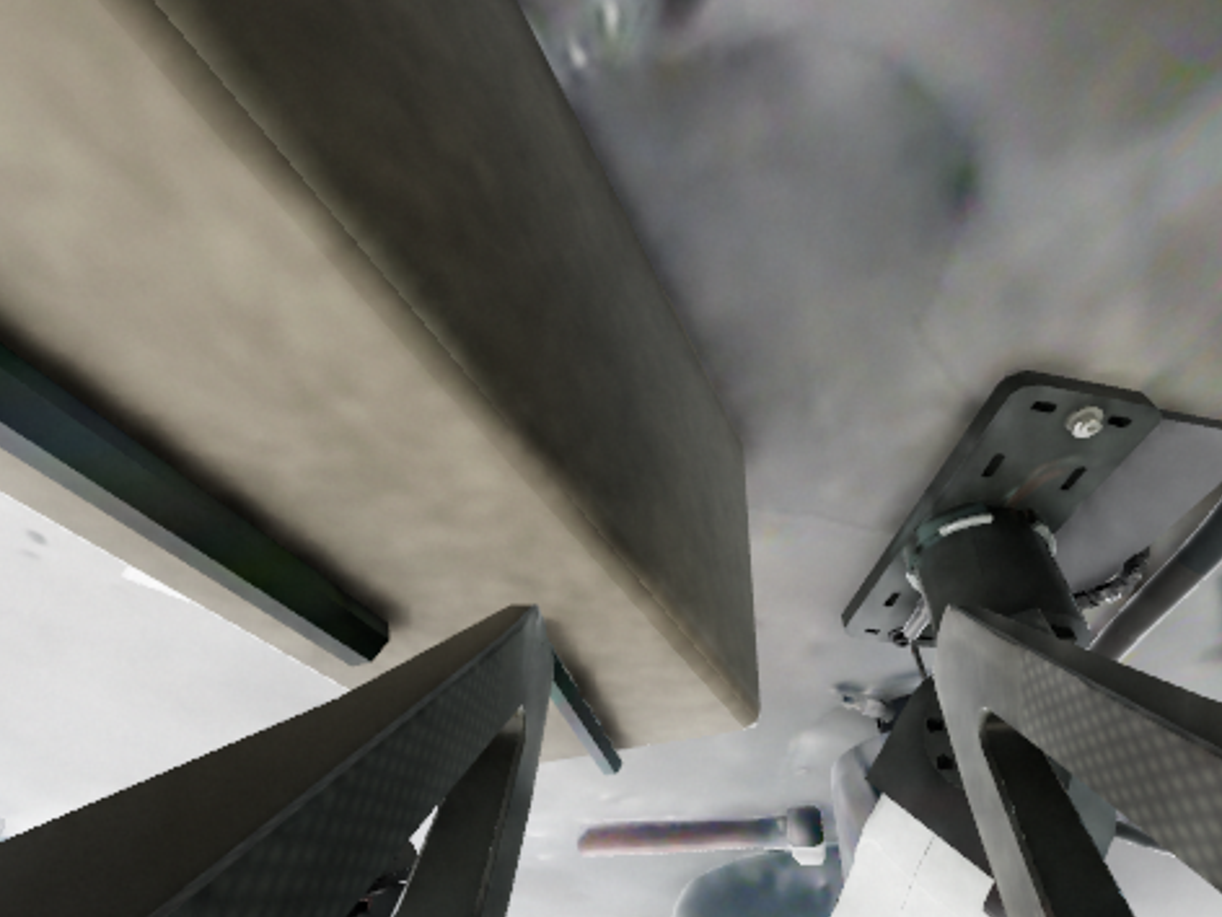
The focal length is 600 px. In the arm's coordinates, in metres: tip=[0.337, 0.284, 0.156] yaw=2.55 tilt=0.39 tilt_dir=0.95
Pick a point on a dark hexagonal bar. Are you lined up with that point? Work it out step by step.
Dark hexagonal bar: pixel (16, 418)
Going straight down, the gripper lands at: (722, 209)
Offset right in the picture ≈ -0.114 m
Offset up in the picture ≈ 0.020 m (as if seen from straight overhead; perspective puts the point's pixel below the landing spot)
Picture right, in the arm's axes = (cos(yaw), sin(yaw)) = (cos(2.55), sin(2.55)) = (-0.830, 0.558)
Picture up, in the arm's axes = (-sin(yaw), cos(yaw)) = (-0.558, -0.830)
Move = offset right · picture right + offset up · picture up = -0.114 · (-0.830, 0.558) + 0.020 · (-0.558, -0.830) = (0.083, -0.080) m
New position = tip + move = (0.337, 0.284) + (0.083, -0.080) = (0.420, 0.204) m
Distance to move = √(0.083² + (-0.080)²) = 0.115 m
Lined up (within 0.02 m)? 0.115 ≥ 0.02, so no
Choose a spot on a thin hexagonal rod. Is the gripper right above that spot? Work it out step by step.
Thin hexagonal rod: pixel (588, 736)
Going straight down, the gripper lands at: (722, 209)
Offset right in the picture ≈ -0.039 m
Offset up in the picture ≈ -0.105 m
Picture right, in the arm's axes = (cos(yaw), sin(yaw)) = (cos(2.55), sin(2.55)) = (-0.830, 0.558)
Picture up, in the arm's axes = (-sin(yaw), cos(yaw)) = (-0.558, -0.830)
Move = offset right · picture right + offset up · picture up = -0.039 · (-0.830, 0.558) + (-0.105) · (-0.558, -0.830) = (0.091, 0.065) m
New position = tip + move = (0.337, 0.284) + (0.091, 0.065) = (0.428, 0.349) m
Distance to move = √(0.091² + 0.065²) = 0.112 m
Lined up (within 0.02 m)? 0.112 ≥ 0.02, so no
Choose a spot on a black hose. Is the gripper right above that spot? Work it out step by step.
Black hose: pixel (1189, 571)
Going straight down, the gripper lands at: (722, 209)
Offset right in the picture ≈ 0.256 m
Offset up in the picture ≈ -0.188 m
Picture right, in the arm's axes = (cos(yaw), sin(yaw)) = (cos(2.55), sin(2.55)) = (-0.830, 0.558)
Picture up, in the arm's axes = (-sin(yaw), cos(yaw)) = (-0.558, -0.830)
Move = offset right · picture right + offset up · picture up = 0.256 · (-0.830, 0.558) + (-0.188) · (-0.558, -0.830) = (-0.108, 0.299) m
New position = tip + move = (0.337, 0.284) + (-0.108, 0.299) = (0.229, 0.583) m
Distance to move = √((-0.108)² + 0.299²) = 0.318 m
Lined up (within 0.02 m)? 0.318 ≥ 0.02, so no
